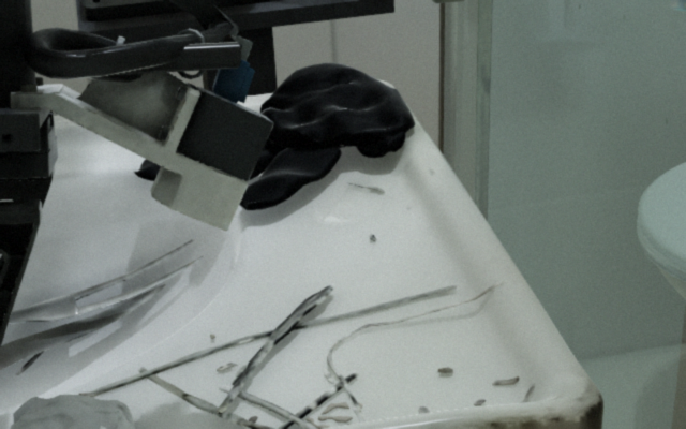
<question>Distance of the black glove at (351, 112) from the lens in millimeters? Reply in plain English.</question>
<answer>Seen from the camera, the black glove at (351, 112) lies at a depth of 710 mm.</answer>
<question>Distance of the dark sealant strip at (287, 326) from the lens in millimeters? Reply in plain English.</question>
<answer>Seen from the camera, the dark sealant strip at (287, 326) lies at a depth of 562 mm.</answer>
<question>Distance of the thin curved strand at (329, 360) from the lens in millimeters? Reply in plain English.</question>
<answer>Seen from the camera, the thin curved strand at (329, 360) lies at a depth of 540 mm.</answer>
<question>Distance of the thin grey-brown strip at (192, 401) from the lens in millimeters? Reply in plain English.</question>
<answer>Seen from the camera, the thin grey-brown strip at (192, 401) lies at a depth of 524 mm.</answer>
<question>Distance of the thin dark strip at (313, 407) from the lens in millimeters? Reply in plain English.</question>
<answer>Seen from the camera, the thin dark strip at (313, 407) lies at a depth of 511 mm.</answer>
